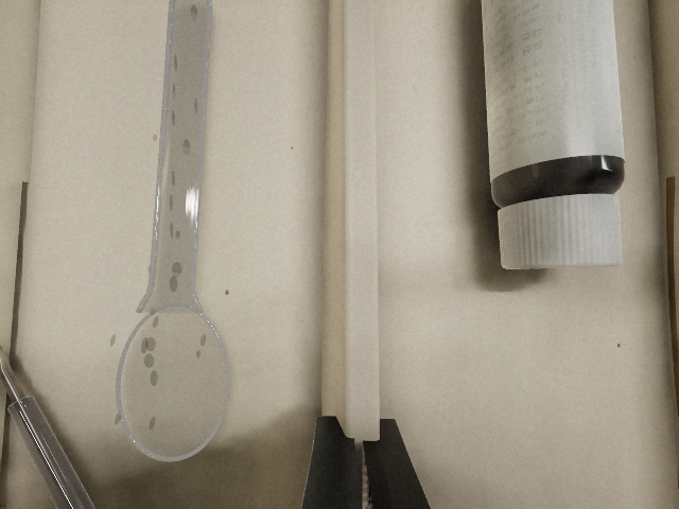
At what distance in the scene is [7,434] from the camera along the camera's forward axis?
0.077 metres

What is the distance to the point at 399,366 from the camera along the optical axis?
78 millimetres

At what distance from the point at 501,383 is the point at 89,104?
0.427 feet

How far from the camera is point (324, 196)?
80 mm

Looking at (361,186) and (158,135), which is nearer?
(361,186)

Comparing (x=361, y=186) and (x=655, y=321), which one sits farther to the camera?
(x=655, y=321)

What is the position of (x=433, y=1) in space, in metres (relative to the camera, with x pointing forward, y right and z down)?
(0.083, 0.026, -0.069)

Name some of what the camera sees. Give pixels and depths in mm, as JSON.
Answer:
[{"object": "clear plastic spoon", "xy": [168, 355], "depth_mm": 75}, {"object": "clear screwdriver", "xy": [36, 425], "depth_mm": 70}, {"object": "small bottle", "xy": [574, 80], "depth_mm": 57}]

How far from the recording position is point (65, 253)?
0.079 metres

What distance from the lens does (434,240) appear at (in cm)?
8.0

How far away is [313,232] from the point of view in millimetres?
80

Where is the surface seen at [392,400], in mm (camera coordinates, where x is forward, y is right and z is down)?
(77, 13, 37)

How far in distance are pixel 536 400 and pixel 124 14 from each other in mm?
149

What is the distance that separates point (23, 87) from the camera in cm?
7.9

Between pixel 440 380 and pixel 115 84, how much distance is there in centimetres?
11.6

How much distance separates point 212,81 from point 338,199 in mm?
54

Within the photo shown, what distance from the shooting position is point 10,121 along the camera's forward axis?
2.99 inches
